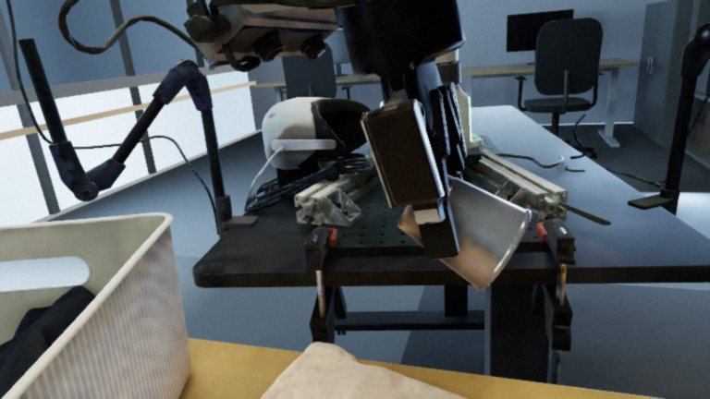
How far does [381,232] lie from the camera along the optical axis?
1.962ft

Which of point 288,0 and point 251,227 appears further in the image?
point 251,227

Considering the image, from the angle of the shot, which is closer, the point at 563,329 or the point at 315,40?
the point at 315,40

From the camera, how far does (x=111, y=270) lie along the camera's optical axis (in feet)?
1.47

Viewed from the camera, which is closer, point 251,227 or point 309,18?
point 309,18

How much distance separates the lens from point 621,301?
6.350 feet

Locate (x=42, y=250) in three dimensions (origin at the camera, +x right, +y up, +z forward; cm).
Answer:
(-29.2, -4.8, 44.0)

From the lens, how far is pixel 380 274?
0.53 meters

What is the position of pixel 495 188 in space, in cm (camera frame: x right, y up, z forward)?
(20.6, 1.6, 69.0)

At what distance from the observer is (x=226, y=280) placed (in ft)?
1.81

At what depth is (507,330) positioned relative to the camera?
656 mm

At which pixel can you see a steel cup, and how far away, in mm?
(487,240), 294 mm

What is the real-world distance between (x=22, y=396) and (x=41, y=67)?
1.402 ft

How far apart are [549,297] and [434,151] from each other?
1.000ft

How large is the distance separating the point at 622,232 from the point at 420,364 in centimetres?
122.4

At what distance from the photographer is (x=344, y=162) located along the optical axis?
685 mm

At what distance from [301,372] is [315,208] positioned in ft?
0.83

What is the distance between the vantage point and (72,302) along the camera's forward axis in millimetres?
432
